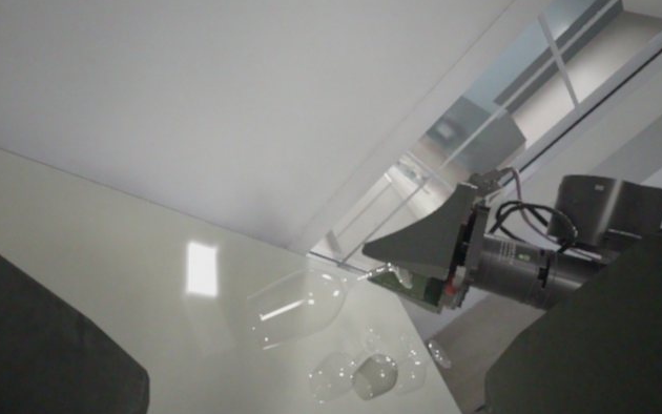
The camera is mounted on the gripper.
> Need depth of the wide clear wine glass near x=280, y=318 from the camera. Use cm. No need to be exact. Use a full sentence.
The wide clear wine glass near x=280, y=318 lies at roughly 28cm from the camera.
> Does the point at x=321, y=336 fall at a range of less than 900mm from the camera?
Yes.
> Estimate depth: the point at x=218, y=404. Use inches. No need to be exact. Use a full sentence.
The estimated depth of the point at x=218, y=404 from the camera is 15in.
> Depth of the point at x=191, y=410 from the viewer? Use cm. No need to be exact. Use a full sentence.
The point at x=191, y=410 is at a depth of 35cm.
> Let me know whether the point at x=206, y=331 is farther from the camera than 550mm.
No.
